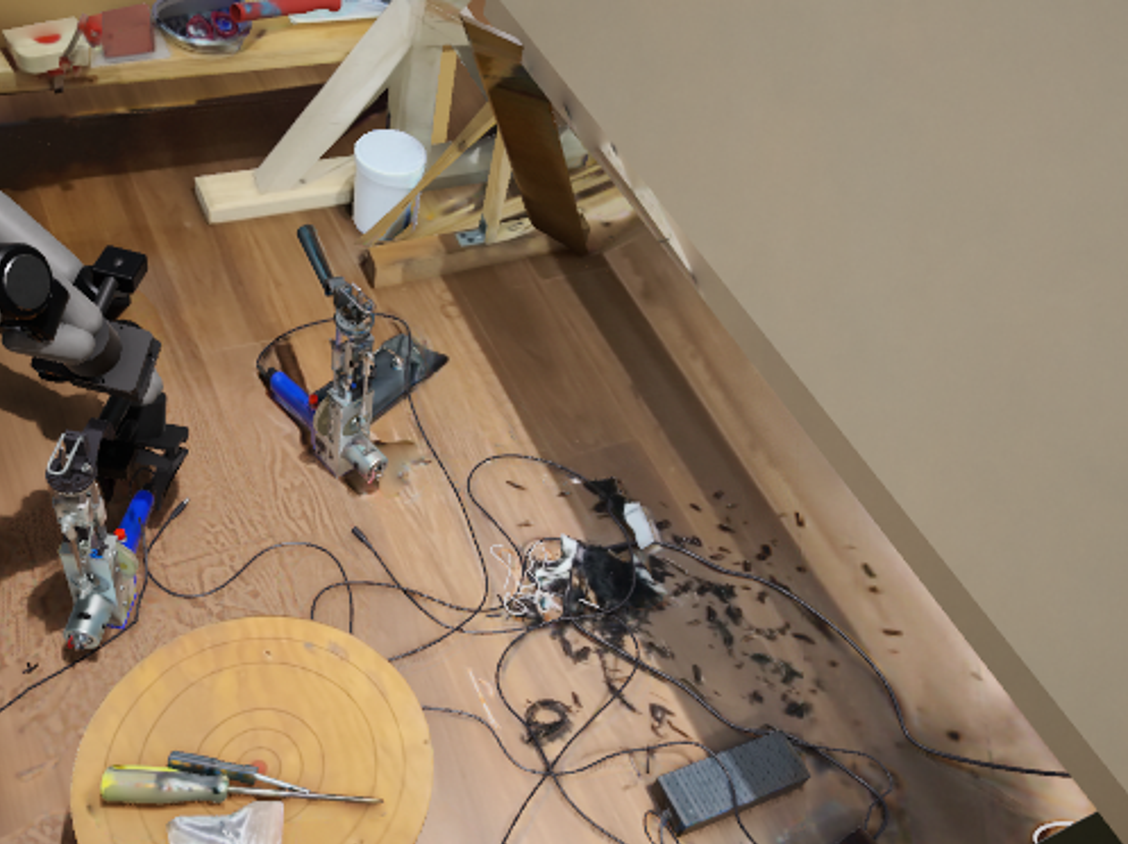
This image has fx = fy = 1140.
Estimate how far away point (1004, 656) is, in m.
1.052
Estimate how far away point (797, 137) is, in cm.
109.8
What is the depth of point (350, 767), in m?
1.147
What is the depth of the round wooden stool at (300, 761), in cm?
109.9
